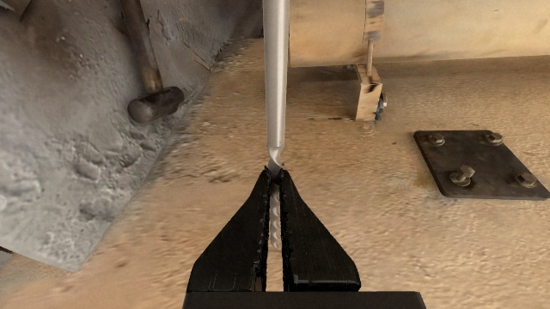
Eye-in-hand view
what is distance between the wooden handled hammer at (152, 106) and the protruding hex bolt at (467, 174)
About 409 millimetres.
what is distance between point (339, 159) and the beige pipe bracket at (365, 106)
About 102 millimetres.
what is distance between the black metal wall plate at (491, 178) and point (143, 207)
About 435 millimetres.
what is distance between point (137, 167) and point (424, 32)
About 443 millimetres.
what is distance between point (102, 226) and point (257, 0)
About 1094 millimetres.
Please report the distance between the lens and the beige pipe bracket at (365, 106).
About 360 millimetres.
